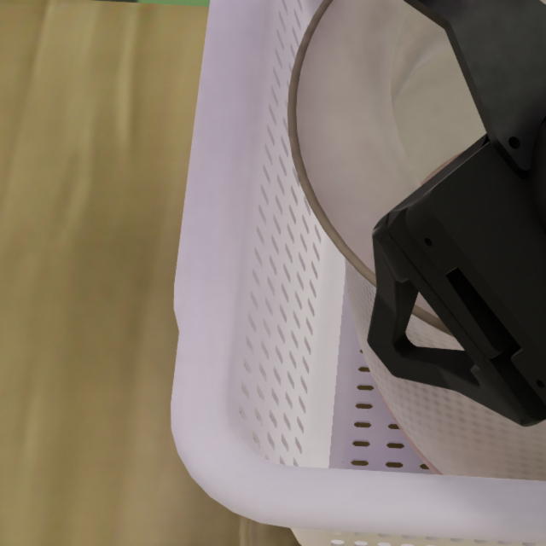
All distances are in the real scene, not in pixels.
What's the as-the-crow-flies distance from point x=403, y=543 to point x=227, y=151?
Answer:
13.9 centimetres
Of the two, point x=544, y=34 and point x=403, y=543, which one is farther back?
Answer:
point x=403, y=543
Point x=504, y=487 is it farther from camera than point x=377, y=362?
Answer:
no
